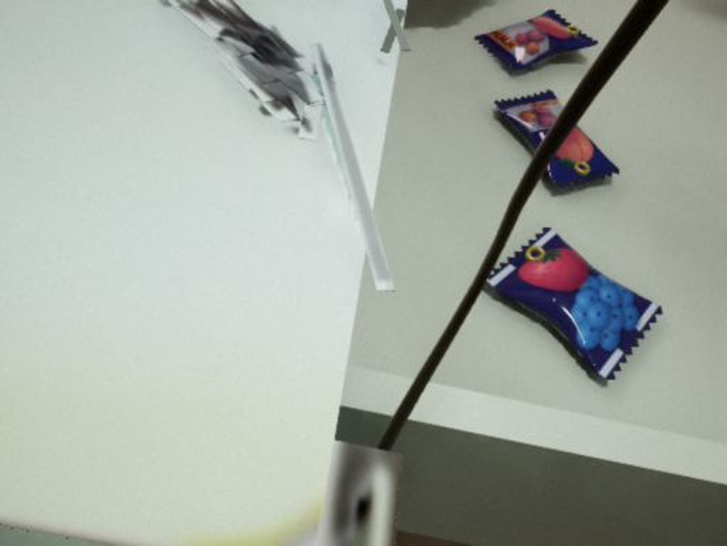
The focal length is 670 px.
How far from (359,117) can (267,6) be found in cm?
4.6

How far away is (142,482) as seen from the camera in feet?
0.317

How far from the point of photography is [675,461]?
0.147 metres

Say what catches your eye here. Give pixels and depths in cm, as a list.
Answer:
- candy packet (509, 46): 34.2 cm
- blue packet (557, 285): 24.1 cm

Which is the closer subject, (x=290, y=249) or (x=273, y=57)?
(x=290, y=249)

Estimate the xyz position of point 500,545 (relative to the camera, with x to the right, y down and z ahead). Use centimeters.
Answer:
(4.0, 7.9, 19.6)

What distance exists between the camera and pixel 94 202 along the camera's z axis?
0.126 meters

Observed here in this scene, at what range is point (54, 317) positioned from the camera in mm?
110

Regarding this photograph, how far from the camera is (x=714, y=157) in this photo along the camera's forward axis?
32.9 centimetres

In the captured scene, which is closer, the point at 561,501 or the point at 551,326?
the point at 561,501

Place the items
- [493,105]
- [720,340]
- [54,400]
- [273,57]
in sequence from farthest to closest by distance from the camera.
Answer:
[493,105], [720,340], [273,57], [54,400]

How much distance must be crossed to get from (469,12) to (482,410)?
0.932 ft

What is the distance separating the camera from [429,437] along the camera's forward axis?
0.147 m

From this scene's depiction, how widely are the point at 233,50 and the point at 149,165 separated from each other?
0.037 metres

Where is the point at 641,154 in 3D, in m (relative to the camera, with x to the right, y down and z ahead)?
(0.132, -0.057, 0.319)

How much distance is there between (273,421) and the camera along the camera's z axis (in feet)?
0.347

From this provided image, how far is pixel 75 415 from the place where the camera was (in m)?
0.101

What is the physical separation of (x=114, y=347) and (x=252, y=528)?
3.7 cm
